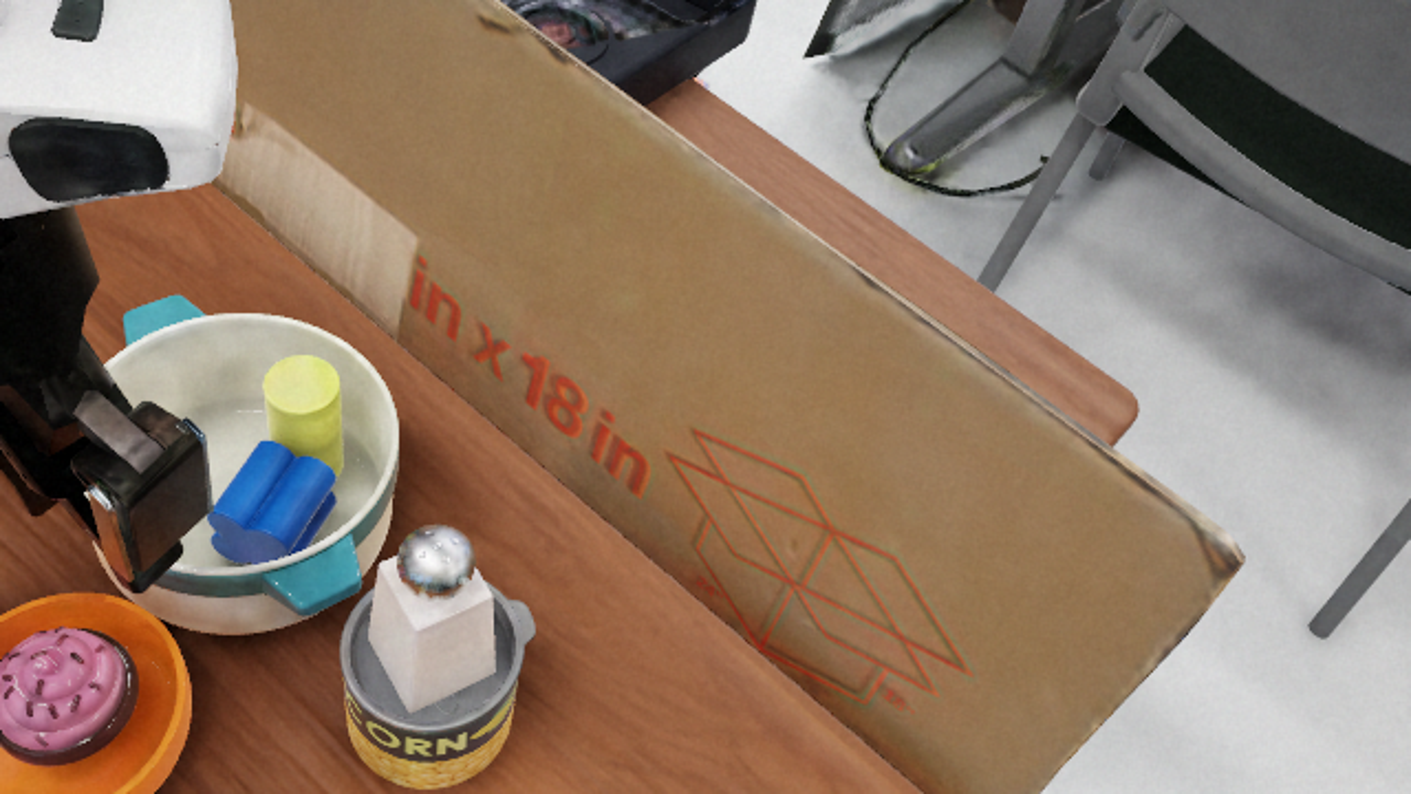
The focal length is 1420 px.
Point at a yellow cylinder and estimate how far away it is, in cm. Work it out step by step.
Location: (316, 391)
Endpoints: (266, 417), (341, 414)
Size in pixels = √((341 - 266)² + (417 - 414)²) = 75 px
Actual size ≈ 2.9 cm
Depth = focal length · actual size / size in pixels = 1420 · 2.9 / 75 = 54.9 cm
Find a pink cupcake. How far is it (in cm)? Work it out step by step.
Location: (78, 684)
Endpoints: (69, 629), (69, 765)
Size in pixels = 765 - 629 = 136 px
Actual size ≈ 4.7 cm
Depth = focal length · actual size / size in pixels = 1420 · 4.7 / 136 = 49.1 cm
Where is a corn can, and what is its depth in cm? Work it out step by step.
Location: (466, 748)
Endpoints: (350, 736), (509, 734)
Size in pixels = √((509 - 350)² + (736 - 734)²) = 159 px
Actual size ≈ 5.9 cm
Depth = focal length · actual size / size in pixels = 1420 · 5.9 / 159 = 52.7 cm
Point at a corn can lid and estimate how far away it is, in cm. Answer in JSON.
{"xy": [356, 647], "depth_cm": 51.9}
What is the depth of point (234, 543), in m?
0.570
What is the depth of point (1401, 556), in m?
1.686
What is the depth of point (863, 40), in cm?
210.8
